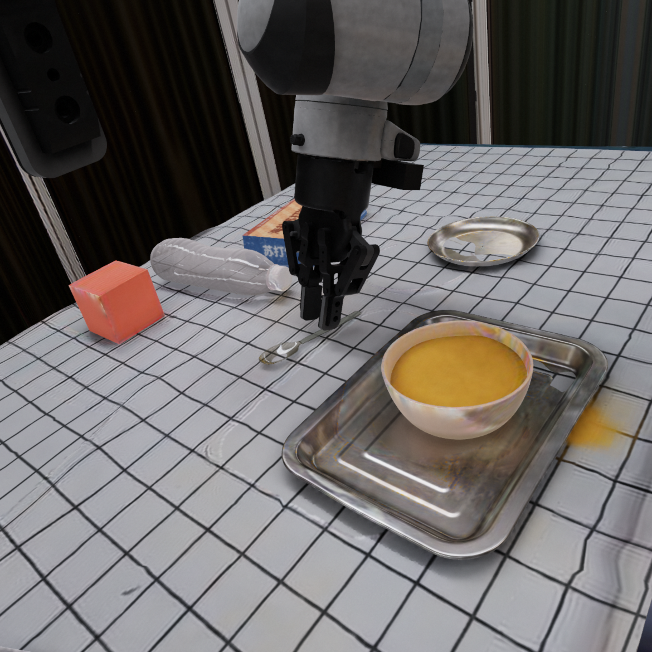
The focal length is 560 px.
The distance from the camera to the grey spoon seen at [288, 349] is 600 millimeters.
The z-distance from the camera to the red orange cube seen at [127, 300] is 669 millimeters.
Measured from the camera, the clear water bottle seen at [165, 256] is 752 millimeters away.
